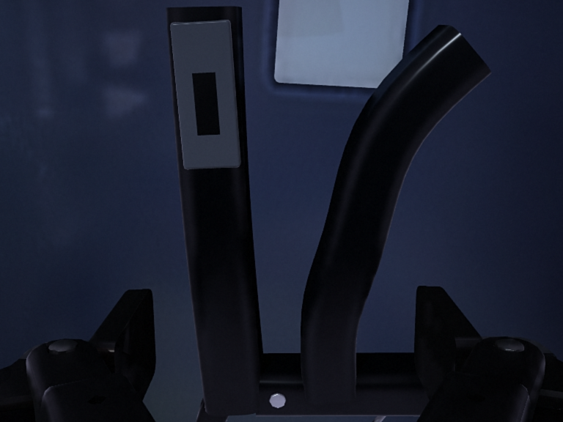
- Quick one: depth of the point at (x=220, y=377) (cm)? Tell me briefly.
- I'd estimate 16.4 centimeters.
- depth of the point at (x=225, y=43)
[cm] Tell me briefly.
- It's 13.9 centimeters away.
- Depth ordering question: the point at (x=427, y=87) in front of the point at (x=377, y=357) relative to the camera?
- Yes
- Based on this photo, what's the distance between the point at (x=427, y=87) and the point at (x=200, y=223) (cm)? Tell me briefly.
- About 6.1 centimeters apart.
